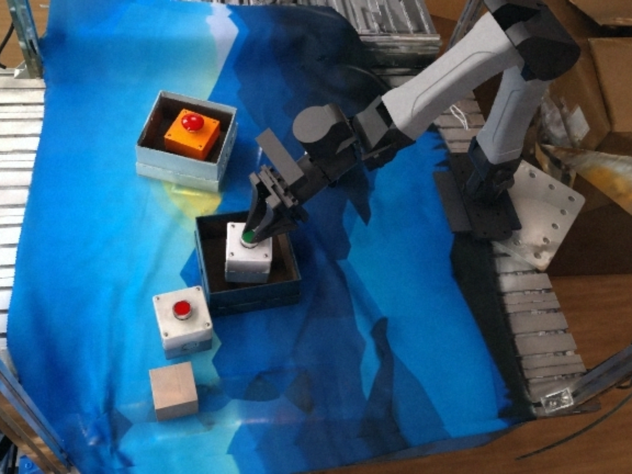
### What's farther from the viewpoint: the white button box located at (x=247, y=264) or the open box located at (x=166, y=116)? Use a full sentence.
Comparing how far the white button box located at (x=247, y=264) and the open box located at (x=166, y=116) are from the camera, the farther is the open box.

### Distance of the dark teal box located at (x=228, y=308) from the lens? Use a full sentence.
Measured from the camera, the dark teal box located at (x=228, y=308) is 96.6 cm away.

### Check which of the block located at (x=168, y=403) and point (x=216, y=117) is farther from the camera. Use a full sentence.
In terms of distance to the camera, between the block located at (x=168, y=403) and point (x=216, y=117) the larger belongs to point (x=216, y=117).

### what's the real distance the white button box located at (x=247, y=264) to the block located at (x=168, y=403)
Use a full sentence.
The white button box located at (x=247, y=264) and the block located at (x=168, y=403) sit about 23.7 cm from each other.

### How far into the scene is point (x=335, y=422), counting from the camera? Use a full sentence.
The camera depth at point (x=335, y=422) is 91.7 cm.

